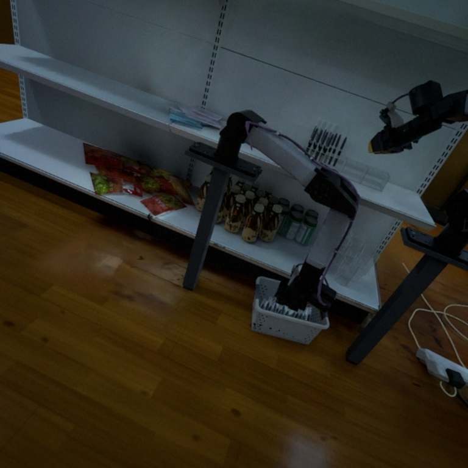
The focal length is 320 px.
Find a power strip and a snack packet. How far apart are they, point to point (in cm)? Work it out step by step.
Power strip: at (432, 359), depth ≈ 115.7 cm
Snack packet: at (106, 186), depth ≈ 125.2 cm
Difference across the image ≈ 139.8 cm
Depth difference = 125.2 − 115.7 = 9.5 cm
Distance = √(difference across the image² + depth difference²) = √(139.8² + 9.5²) = 140.1 cm
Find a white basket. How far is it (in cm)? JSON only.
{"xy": [293, 329], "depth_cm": 104.1}
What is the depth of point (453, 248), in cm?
77.3
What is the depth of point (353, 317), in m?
1.228
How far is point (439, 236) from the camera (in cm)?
79.8
